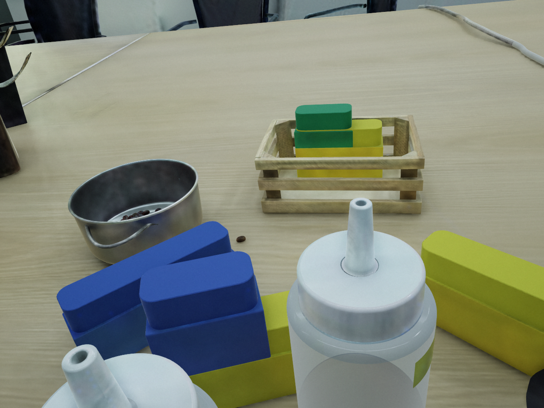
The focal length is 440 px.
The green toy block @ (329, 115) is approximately 0.059 meters in width.
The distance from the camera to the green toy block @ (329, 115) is 0.459 meters.
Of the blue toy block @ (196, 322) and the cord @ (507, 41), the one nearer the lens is the blue toy block.
